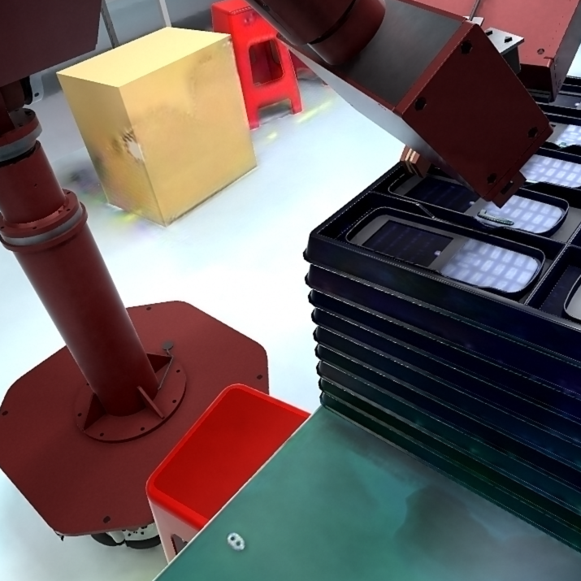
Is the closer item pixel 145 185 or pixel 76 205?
pixel 76 205

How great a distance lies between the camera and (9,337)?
1815 millimetres

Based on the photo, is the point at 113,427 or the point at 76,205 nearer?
the point at 76,205

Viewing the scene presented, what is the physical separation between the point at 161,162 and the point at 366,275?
186.3 cm

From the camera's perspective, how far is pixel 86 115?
6.850 ft

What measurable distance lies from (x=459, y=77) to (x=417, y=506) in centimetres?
29.6

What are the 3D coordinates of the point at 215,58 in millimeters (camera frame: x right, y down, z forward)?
(-284, -881, 2108)

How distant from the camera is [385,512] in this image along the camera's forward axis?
0.39 m

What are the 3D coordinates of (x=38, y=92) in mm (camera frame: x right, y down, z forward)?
(-372, -293, 822)

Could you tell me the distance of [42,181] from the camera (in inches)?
34.24

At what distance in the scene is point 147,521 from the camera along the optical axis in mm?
1009

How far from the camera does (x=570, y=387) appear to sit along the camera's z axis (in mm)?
290

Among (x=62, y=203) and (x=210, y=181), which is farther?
(x=210, y=181)

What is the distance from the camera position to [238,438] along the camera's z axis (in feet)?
2.84

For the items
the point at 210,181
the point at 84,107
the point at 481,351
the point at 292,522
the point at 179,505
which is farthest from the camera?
the point at 210,181

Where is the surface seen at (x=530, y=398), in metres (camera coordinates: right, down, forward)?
(0.136, 0.061, 0.312)

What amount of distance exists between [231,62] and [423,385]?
2.07 metres

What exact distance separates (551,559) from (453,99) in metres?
0.30

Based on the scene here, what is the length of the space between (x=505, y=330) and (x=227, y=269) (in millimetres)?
1674

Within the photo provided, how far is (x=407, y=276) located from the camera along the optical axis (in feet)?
1.08

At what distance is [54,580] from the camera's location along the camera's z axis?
3.885 feet

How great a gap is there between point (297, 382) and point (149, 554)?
549 millimetres

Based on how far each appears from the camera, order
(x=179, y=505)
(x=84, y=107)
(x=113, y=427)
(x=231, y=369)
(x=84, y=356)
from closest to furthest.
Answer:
(x=179, y=505), (x=84, y=356), (x=113, y=427), (x=231, y=369), (x=84, y=107)
